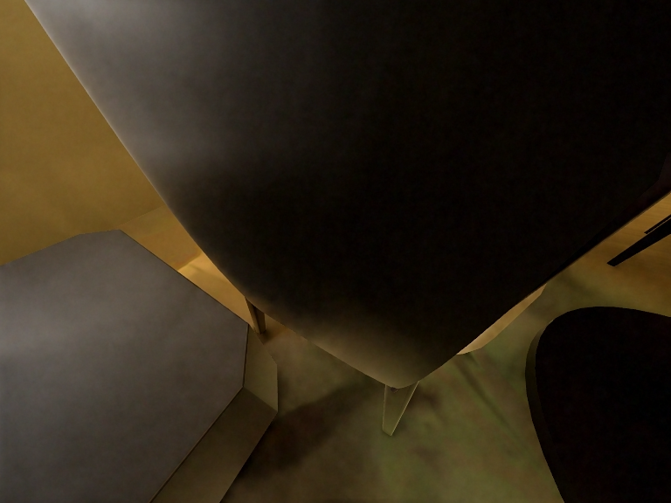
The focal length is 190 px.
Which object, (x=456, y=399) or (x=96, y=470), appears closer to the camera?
(x=96, y=470)

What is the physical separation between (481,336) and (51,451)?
45.0cm

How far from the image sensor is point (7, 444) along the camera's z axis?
8.29 inches

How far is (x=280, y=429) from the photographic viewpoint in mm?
401

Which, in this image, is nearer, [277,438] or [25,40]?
[277,438]

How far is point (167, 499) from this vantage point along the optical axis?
20.0 cm

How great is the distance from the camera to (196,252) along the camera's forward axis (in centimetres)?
78.8

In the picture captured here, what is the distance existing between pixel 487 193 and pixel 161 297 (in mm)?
467

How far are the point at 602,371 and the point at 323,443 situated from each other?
621mm

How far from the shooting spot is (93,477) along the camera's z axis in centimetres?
19.3

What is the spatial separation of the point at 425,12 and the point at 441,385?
0.597m

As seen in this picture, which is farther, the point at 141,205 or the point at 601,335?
the point at 141,205

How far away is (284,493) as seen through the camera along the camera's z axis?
0.340 meters

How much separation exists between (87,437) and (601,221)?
424 millimetres

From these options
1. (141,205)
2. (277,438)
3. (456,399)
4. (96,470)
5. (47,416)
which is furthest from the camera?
(141,205)

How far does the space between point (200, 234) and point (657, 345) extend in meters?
0.955

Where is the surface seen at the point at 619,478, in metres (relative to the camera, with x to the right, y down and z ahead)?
(0.465, 0.373, 0.318)

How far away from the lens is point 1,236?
0.670 meters

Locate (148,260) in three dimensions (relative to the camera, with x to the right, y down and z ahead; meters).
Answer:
(-0.395, 0.019, 0.410)

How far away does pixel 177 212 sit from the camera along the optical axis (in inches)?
6.16

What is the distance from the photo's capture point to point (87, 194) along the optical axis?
81.5 centimetres

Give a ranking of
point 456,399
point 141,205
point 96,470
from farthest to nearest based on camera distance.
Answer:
point 141,205 > point 456,399 > point 96,470

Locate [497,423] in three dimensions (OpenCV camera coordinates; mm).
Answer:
(338, 360, 404)
